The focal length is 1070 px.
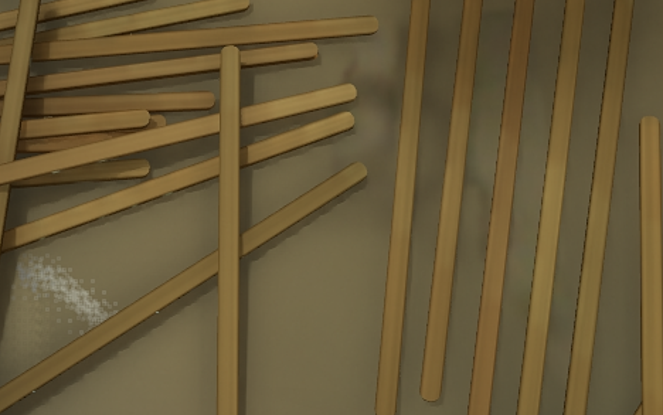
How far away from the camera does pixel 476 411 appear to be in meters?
0.247

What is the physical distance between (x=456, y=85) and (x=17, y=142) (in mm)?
111

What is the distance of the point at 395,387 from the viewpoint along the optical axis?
24.9 cm

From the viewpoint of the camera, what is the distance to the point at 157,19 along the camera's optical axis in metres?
0.283

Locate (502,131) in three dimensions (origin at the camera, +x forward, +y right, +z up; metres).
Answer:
(0.269, 0.043, 0.019)

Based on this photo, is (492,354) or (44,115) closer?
(492,354)

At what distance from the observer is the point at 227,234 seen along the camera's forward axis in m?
0.258

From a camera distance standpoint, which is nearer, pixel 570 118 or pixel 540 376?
pixel 540 376

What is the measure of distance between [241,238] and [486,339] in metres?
0.063

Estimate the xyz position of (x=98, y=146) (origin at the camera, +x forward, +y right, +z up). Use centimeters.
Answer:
(26.4, -5.7, 1.5)

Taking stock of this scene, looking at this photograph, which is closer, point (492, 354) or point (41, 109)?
point (492, 354)

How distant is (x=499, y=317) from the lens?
0.254 metres

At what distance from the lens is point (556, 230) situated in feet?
0.854

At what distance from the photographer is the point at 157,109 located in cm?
27.4

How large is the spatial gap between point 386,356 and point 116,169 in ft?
0.270

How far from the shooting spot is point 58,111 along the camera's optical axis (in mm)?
275

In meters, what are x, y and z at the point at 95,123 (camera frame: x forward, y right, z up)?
(0.268, -0.059, 0.021)

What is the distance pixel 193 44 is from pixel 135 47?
1.5 centimetres

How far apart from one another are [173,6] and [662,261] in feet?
0.460

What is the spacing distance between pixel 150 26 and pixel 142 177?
0.138 feet

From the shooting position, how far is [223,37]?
0.916 ft
